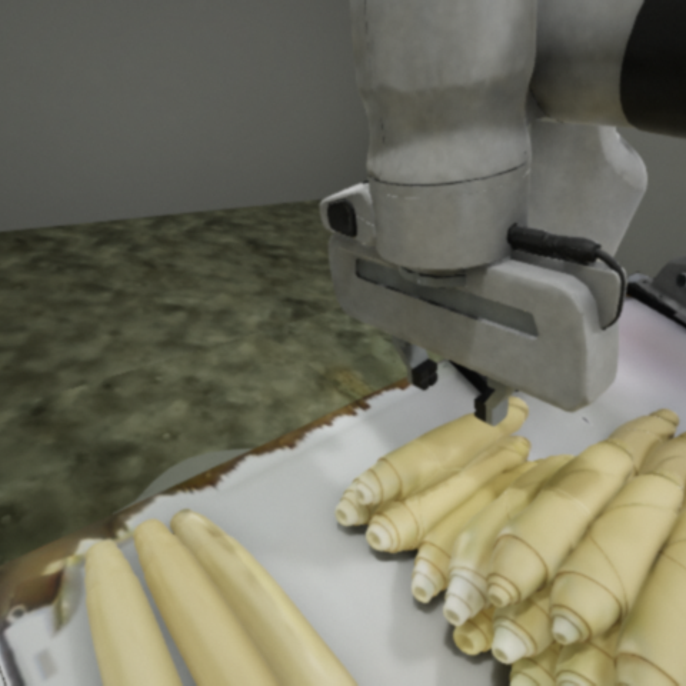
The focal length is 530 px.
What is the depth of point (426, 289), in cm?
32.8
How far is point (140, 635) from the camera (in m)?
0.26
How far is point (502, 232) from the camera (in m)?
0.27
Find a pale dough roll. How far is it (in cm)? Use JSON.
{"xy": [459, 435], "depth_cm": 39.1}
